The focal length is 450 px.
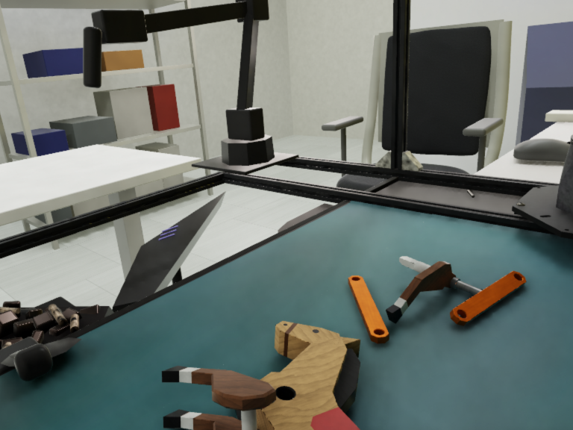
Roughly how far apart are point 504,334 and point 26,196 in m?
0.984

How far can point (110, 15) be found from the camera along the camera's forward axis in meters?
0.699

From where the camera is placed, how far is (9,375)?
337 millimetres

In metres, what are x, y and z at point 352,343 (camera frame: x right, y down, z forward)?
(0.047, 0.092, 0.332)

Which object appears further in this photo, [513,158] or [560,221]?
[513,158]

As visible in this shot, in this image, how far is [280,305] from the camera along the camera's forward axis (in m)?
0.417

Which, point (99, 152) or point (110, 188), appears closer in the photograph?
point (110, 188)

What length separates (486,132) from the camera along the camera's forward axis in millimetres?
1509

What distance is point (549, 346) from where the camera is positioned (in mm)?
346

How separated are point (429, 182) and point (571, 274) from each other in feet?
1.128

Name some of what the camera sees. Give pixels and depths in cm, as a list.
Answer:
- computer mouse (541, 148): 83.4 cm
- link (507, 284): 41.7 cm

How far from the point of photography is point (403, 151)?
791mm

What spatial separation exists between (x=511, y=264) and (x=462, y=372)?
0.191 metres

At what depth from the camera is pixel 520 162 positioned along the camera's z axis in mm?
858

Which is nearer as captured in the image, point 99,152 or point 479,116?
point 99,152

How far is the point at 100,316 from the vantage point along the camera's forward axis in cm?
45.2

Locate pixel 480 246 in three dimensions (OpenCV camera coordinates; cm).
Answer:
(21.1, 3.5, 51.5)

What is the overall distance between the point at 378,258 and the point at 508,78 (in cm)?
154.4
